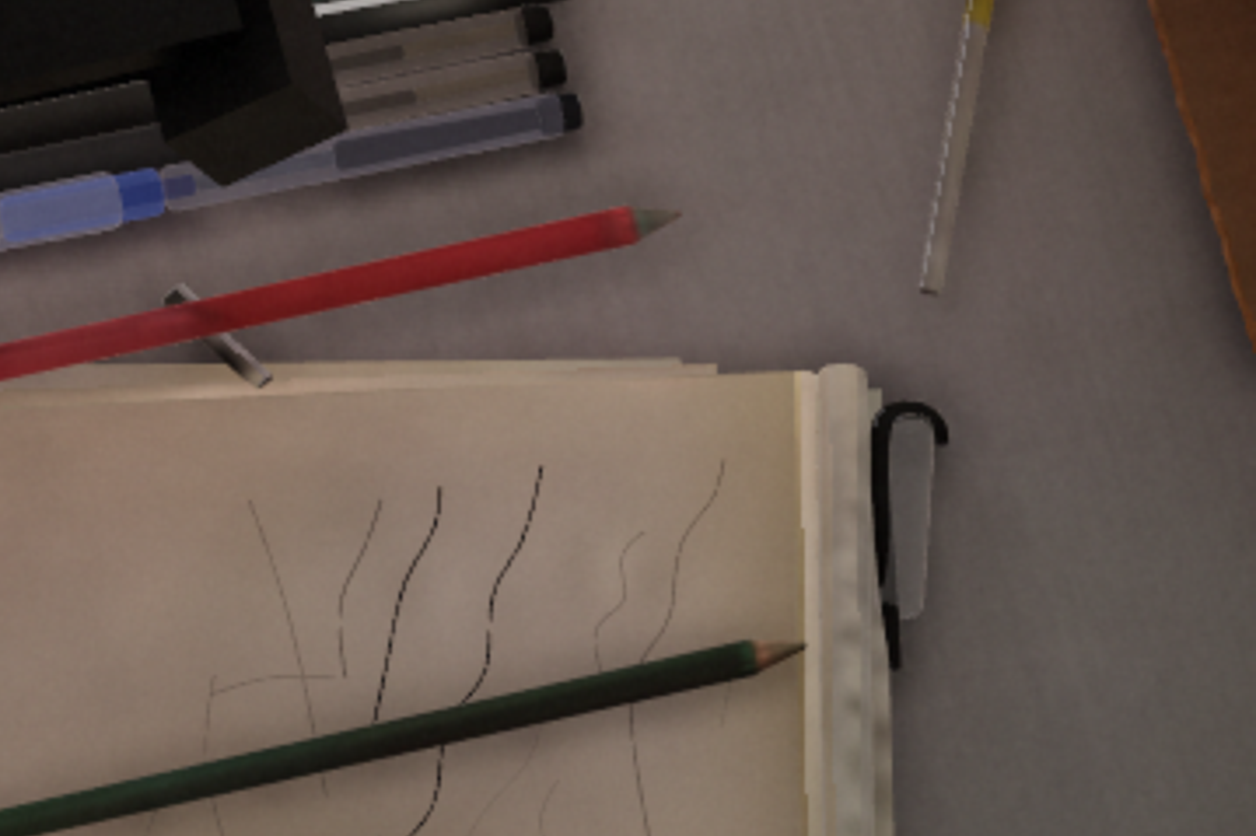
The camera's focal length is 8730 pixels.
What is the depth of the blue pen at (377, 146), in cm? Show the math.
True size ≈ 8.6 cm
Edges: (119, 198), (584, 106)
Apparent size = sqrt((584 - 119)^2 + (198 - 106)^2) = 474 px
Depth = focal length * true size / apparent size = 8730 * 8.6 / 474 = 158.4 cm
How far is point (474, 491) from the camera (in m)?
1.549
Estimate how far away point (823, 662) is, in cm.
152.9
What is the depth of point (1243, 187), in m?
1.576
